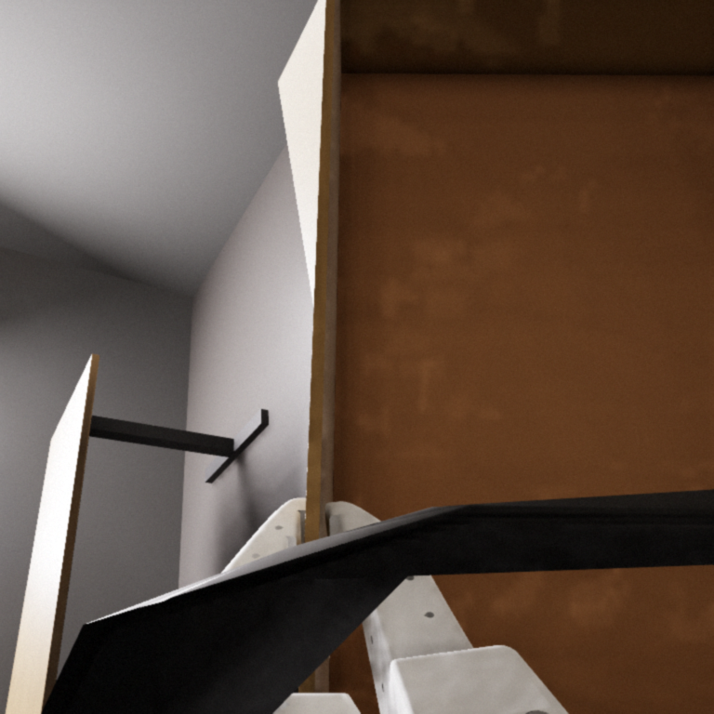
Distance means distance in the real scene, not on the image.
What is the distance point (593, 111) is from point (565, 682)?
0.249m

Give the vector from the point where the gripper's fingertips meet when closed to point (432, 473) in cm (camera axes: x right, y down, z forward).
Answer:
(2.0, 0.6, 7.4)

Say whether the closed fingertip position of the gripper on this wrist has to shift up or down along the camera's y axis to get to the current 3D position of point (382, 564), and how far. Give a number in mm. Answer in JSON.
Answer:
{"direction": "up", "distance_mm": 17}

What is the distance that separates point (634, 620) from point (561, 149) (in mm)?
202

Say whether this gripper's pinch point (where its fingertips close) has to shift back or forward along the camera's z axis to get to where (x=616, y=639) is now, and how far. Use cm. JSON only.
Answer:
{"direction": "forward", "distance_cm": 4.9}

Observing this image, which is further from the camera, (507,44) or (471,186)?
(507,44)

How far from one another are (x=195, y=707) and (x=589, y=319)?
0.234m

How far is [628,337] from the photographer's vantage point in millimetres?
260

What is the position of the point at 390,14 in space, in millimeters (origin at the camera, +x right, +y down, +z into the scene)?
(15, -155, 307)

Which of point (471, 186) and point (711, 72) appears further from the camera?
point (711, 72)

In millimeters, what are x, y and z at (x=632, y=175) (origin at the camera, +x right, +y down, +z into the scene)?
(122, -81, 302)

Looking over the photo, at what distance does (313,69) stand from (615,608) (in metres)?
0.993

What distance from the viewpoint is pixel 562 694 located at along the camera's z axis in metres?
0.200

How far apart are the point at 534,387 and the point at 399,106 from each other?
15.5cm

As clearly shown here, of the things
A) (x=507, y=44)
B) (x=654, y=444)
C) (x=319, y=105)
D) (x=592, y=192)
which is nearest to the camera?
(x=654, y=444)

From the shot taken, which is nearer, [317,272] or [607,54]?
[317,272]

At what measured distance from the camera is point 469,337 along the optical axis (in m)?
0.260

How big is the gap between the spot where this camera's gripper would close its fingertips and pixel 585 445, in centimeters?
10.9

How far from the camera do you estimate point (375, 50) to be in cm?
32.3

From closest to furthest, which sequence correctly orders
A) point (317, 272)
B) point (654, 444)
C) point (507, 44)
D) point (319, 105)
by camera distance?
point (317, 272) < point (654, 444) < point (507, 44) < point (319, 105)

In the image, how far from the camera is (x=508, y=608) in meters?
0.212

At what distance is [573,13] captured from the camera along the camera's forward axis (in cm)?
30.7

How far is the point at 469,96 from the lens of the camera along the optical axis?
1.071ft

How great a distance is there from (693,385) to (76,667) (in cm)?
24.0

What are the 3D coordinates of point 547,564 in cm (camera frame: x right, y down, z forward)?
(1.4, 1.6, 5.2)

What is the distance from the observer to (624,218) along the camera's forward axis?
0.289 meters

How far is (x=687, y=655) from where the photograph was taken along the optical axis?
20.6 cm
